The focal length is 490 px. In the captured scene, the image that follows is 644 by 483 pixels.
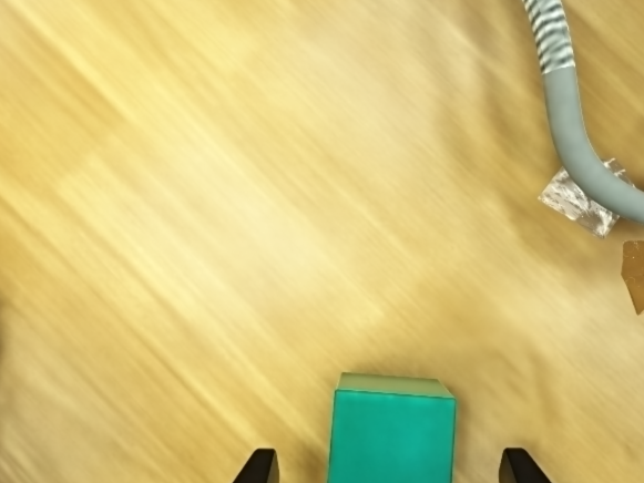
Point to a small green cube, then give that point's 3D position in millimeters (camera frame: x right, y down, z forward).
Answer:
(399, 435), at (16, 40, 98)

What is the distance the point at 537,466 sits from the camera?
9.1cm

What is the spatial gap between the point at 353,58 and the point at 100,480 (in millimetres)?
128

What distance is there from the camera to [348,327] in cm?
12.7

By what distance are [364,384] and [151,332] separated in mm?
59

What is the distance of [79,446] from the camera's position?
130mm

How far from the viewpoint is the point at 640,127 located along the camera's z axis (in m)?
0.126

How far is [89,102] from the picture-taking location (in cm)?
14.1

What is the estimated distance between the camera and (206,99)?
138 mm

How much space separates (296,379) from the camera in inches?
4.99

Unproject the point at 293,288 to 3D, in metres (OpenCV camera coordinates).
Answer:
(-0.007, 0.013, 0.130)

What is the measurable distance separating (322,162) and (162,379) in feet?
0.230

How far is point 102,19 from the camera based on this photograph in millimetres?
143

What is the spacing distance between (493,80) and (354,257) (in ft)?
0.203

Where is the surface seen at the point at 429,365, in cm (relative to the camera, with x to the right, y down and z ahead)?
(2.8, 3.2, 12.4)
